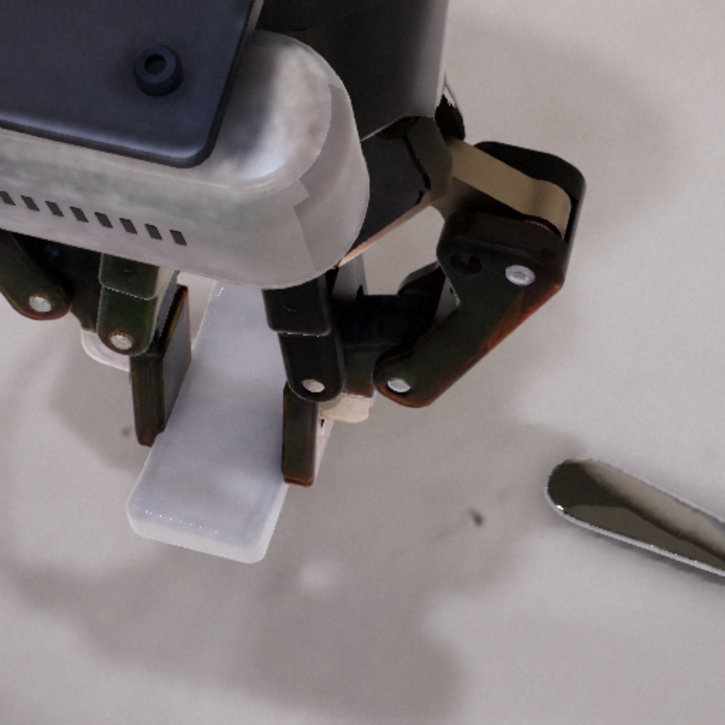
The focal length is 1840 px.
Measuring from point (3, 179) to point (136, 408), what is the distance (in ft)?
0.684

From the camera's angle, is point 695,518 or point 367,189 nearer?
point 367,189

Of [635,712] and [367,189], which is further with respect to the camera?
[635,712]

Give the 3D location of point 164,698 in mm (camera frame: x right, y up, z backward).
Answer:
(-47, -80, -439)

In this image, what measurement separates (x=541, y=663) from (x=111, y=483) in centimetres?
11.9

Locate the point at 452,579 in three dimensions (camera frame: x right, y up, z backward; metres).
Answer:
(0.023, -0.055, -0.462)

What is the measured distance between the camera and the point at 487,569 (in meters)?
0.464

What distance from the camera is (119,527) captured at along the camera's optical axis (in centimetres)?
46.7

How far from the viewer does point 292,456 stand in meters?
0.409

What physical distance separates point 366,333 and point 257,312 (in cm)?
6.3

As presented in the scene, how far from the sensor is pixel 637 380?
1.649 feet

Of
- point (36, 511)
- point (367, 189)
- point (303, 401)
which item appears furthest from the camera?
point (36, 511)

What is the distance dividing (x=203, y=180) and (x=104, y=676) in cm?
26.5

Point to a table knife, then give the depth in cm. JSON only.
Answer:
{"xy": [606, 499], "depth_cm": 47.2}

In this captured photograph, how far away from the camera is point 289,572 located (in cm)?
46.1

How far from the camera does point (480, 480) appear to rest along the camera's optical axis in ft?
1.577

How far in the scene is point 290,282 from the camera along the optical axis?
21.9 centimetres

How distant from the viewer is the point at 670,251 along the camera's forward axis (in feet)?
1.743
